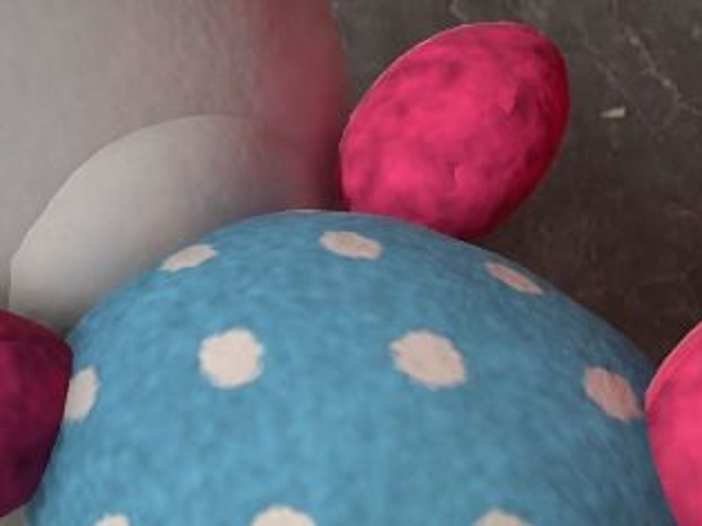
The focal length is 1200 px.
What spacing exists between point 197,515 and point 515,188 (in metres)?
0.069

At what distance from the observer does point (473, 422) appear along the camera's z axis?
122 millimetres

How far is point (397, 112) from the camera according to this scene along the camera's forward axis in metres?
0.164

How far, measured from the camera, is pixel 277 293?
134mm

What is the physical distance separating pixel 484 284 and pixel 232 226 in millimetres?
32

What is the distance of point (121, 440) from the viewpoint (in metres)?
0.127

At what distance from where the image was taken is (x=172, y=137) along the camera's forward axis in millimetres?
150

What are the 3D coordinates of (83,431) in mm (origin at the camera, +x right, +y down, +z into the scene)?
(-28, 18, 131)

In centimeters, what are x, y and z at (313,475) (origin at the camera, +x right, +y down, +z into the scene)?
(-0.4, 2.1, 11.8)

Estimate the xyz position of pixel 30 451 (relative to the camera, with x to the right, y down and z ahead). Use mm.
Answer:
(-34, 20, 131)

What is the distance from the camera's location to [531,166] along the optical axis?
0.542ft

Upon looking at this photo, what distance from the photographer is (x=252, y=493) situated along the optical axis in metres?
0.118

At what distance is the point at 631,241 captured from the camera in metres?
0.289

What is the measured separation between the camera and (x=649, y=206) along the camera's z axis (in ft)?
0.963
